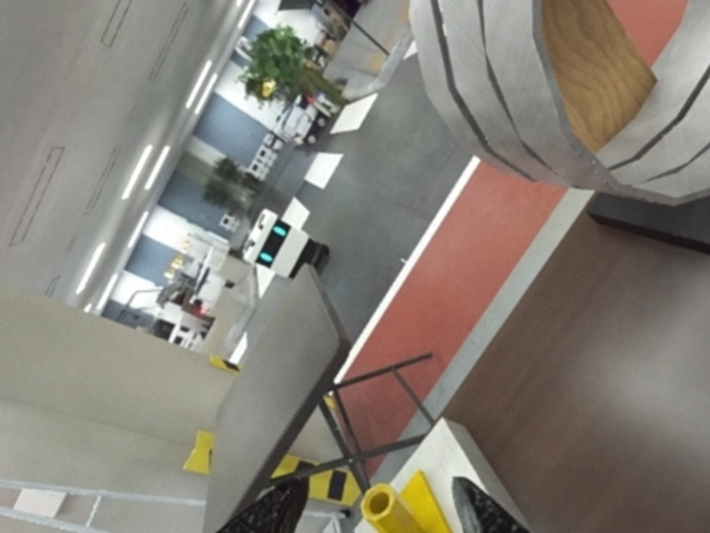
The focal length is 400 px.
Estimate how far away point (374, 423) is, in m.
2.052
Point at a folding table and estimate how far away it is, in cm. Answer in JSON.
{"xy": [253, 449], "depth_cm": 115.0}
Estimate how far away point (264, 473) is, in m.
1.058
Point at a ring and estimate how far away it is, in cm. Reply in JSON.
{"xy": [696, 53], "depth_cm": 18.6}
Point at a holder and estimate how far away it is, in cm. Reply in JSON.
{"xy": [414, 530], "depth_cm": 21.2}
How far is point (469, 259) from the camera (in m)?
1.994
